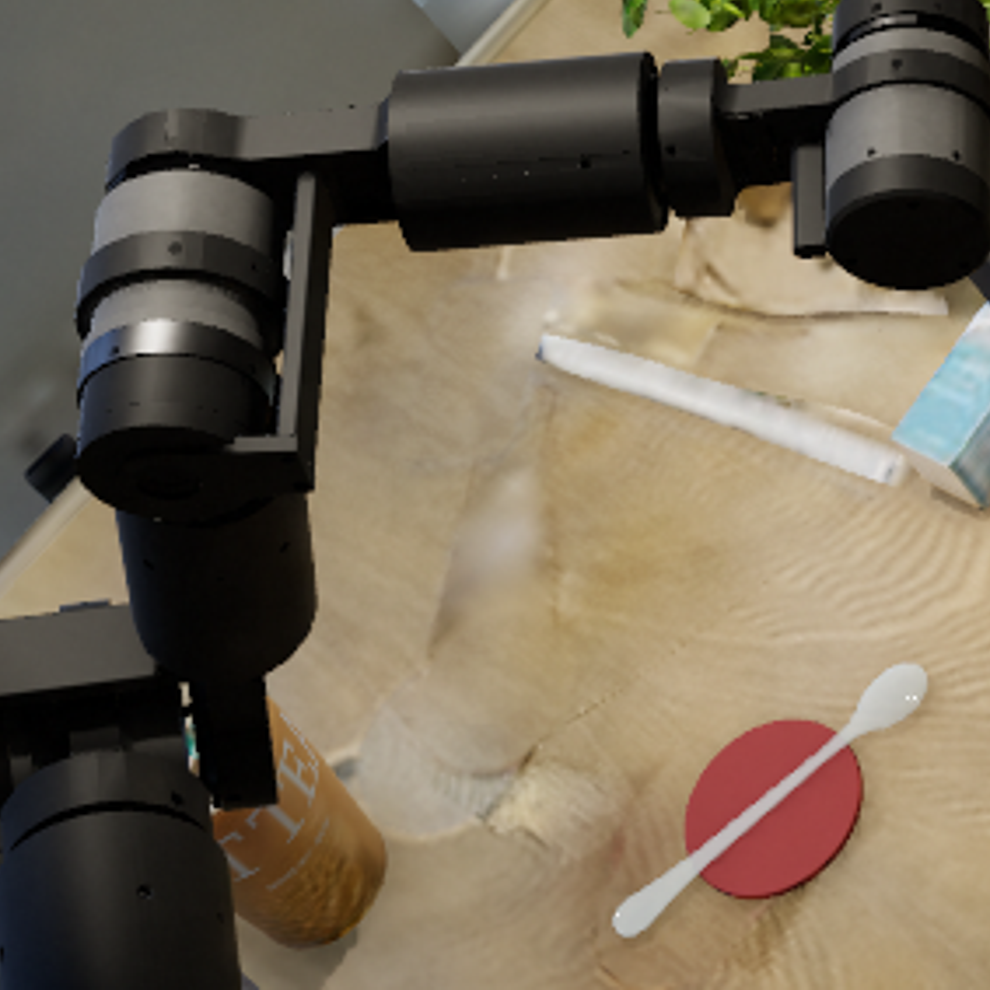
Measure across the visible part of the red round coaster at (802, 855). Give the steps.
Physical size ≈ 7.6 cm
Edges: (734, 895), (863, 781)
Size in the image = √((863 - 734)² + (895 - 781)²) = 172 px
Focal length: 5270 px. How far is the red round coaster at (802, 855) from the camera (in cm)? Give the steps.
Depth = focal length × physical size / size in the image = 5270 × 7.6 / 172 = 232.9 cm
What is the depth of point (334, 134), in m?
1.907
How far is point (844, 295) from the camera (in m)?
2.509
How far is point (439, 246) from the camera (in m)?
1.908
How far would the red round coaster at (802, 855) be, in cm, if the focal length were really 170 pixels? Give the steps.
Depth = focal length × physical size / size in the image = 170 × 7.6 / 172 = 7.5 cm
